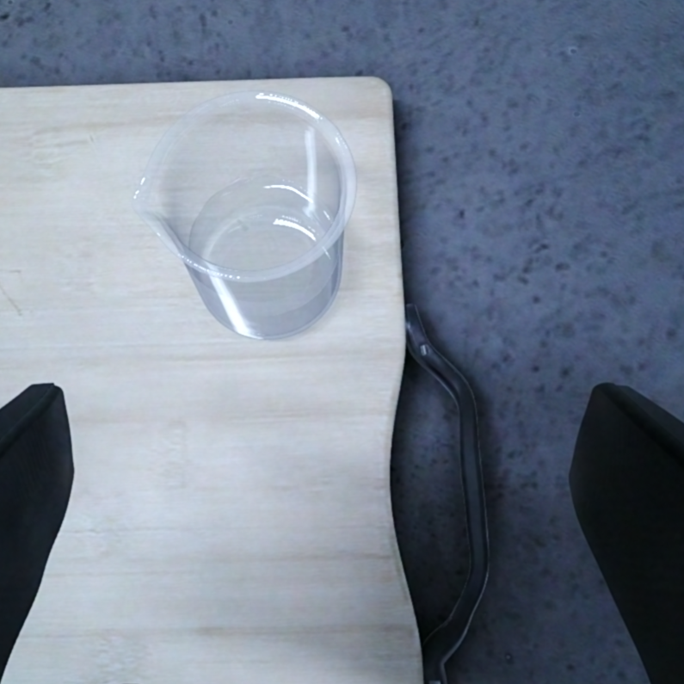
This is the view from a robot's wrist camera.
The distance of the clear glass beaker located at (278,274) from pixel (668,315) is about 14.9cm.
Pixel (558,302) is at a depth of 25.1cm.
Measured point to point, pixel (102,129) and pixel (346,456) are 13.4cm apart.
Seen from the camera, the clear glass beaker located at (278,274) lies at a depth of 16.5cm.
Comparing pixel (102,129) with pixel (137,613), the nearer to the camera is pixel (137,613).
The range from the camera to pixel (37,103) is 24.6cm.
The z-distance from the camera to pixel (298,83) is 25.0cm.
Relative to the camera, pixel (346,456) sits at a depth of 21.5cm.
